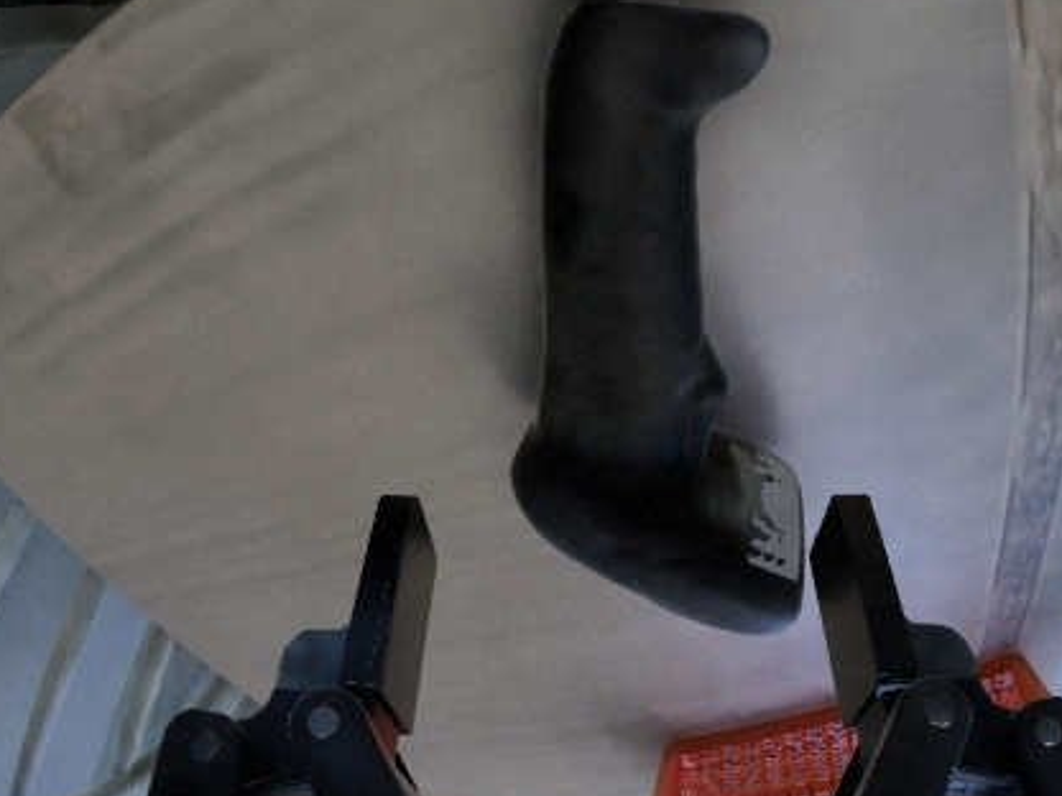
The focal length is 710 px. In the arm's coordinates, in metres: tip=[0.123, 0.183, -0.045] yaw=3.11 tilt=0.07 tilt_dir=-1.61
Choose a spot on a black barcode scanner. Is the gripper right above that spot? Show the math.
Black barcode scanner: at (710, 544)
Where the gripper would land: (620, 351)
Gap right in the image ≈ 0.023 m
Gap up in the image ≈ -0.045 m
Image right, in the arm's axes = (cos(yaw), sin(yaw)) = (cos(3.11), sin(3.11)) = (-1.000, 0.032)
Image up, in the arm's axes = (-sin(yaw), cos(yaw)) = (-0.032, -1.000)
Move = gap right · image right + gap up · image up = 0.023 · (-1.000, 0.032) + (-0.045) · (-0.032, -1.000) = (-0.022, 0.046) m
Target = tip + move = (0.123, 0.183) + (-0.022, 0.046) = (0.101, 0.229) m
Length of the move = √((-0.022)² + 0.046²) = 0.051 m
Lined up (within 0.02 m)? 0.051 ≥ 0.02, so no
